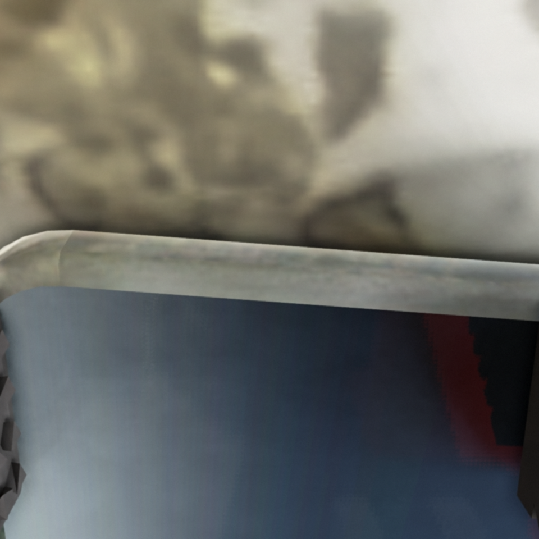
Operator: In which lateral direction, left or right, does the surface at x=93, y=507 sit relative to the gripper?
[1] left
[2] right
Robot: 1
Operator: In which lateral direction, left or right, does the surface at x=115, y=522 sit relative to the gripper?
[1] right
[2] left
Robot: 2
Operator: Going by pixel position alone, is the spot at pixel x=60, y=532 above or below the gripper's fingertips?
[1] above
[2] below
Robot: 2
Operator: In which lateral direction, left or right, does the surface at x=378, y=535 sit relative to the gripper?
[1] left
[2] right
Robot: 2
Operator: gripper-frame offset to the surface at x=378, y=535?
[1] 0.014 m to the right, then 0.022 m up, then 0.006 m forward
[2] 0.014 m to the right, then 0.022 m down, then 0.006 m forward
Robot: 2
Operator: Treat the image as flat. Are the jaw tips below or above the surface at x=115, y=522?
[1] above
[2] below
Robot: 1
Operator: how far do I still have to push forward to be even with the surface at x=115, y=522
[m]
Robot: 0.006 m
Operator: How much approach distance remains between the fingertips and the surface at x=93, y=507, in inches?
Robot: 0.2 in
